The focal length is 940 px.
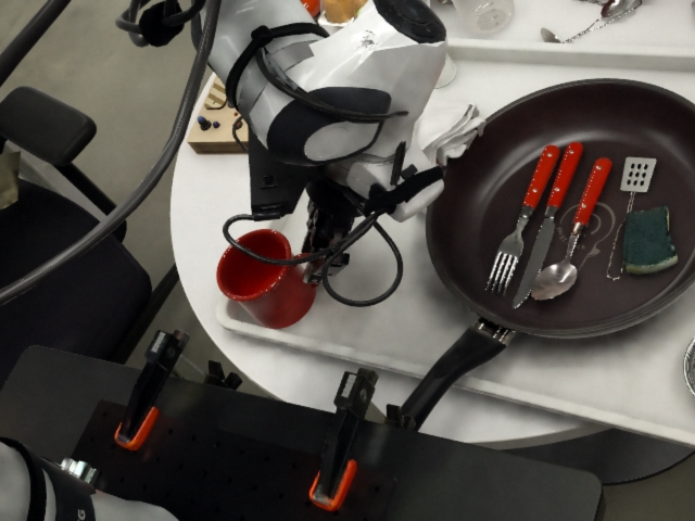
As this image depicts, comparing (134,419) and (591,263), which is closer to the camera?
(134,419)

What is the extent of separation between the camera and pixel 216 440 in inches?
31.02

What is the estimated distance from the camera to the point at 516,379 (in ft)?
3.000

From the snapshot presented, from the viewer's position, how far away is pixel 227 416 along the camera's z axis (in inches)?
31.74

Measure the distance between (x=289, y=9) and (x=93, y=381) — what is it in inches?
15.41

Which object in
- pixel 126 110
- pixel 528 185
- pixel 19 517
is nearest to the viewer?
pixel 19 517

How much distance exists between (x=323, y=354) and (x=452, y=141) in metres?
0.267

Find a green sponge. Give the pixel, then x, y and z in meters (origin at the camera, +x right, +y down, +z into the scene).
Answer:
(640, 246), at (0.288, -0.013, 0.914)

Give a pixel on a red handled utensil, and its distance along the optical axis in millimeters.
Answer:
(553, 283), 946 millimeters

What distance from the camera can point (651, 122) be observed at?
992 mm

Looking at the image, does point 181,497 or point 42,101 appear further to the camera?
point 42,101

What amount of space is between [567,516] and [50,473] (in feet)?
1.132

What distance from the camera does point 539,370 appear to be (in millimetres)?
910

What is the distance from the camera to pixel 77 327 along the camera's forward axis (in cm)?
160.2

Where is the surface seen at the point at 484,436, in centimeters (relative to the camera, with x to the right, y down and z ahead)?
(13.3, 17.0, 90.1)

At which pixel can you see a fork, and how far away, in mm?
(534, 192), 1005 mm

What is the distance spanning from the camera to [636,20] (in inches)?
43.78

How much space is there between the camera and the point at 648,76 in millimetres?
1052

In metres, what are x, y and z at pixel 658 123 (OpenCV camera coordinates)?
(0.330, -0.146, 0.986)

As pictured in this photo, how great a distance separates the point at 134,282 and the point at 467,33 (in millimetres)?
738

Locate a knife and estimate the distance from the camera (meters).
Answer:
(543, 248), 0.974 meters
